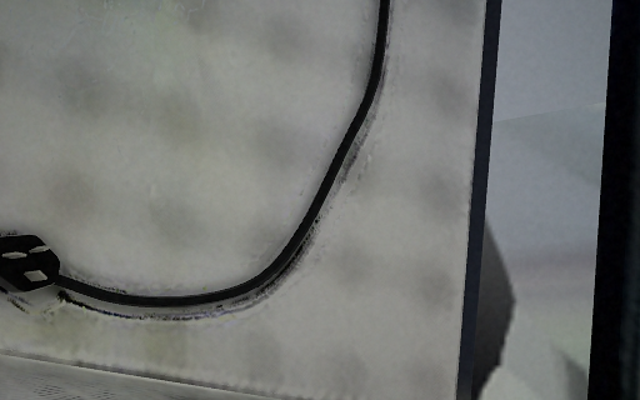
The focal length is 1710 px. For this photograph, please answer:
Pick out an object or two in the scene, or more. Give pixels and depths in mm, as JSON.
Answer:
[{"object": "black power cord", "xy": [25, 255], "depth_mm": 964}]

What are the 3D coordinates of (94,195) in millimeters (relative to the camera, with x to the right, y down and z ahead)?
(-137, -3, 1035)

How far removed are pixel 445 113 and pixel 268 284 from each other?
209 mm

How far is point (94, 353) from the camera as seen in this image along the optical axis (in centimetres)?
102.5

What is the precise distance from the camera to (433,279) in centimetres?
121.1

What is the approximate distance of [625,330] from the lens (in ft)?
4.164

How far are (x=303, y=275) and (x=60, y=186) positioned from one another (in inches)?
7.57

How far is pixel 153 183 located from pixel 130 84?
63 millimetres

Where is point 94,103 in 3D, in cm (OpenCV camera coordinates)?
(-13.8, -5.9, 104.2)

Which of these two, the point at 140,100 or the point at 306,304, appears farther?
the point at 306,304

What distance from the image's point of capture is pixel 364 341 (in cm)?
116.4

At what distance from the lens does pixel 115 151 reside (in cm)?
104.8

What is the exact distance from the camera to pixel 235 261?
1100 mm

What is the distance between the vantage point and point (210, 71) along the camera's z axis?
110.1 cm

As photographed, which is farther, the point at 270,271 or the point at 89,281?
the point at 270,271

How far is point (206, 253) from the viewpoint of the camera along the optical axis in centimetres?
108.6

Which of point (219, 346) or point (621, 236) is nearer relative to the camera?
point (219, 346)

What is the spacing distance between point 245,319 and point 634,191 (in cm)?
35.3
